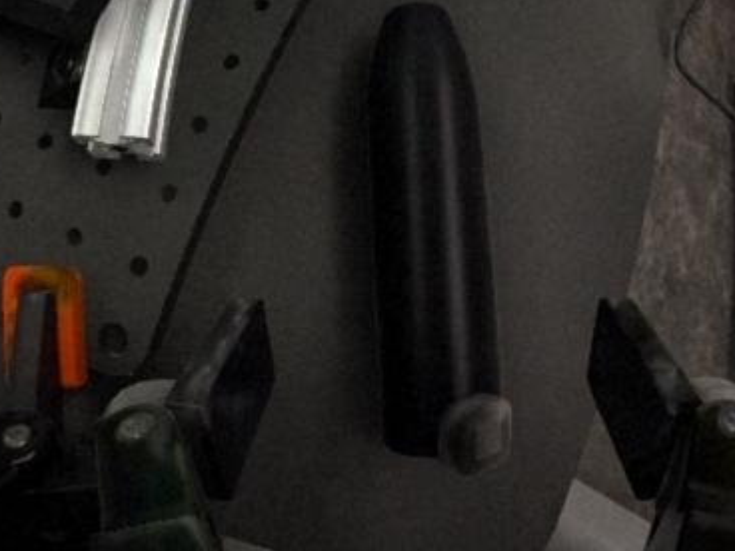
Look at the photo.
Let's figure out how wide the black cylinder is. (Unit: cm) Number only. 3.7
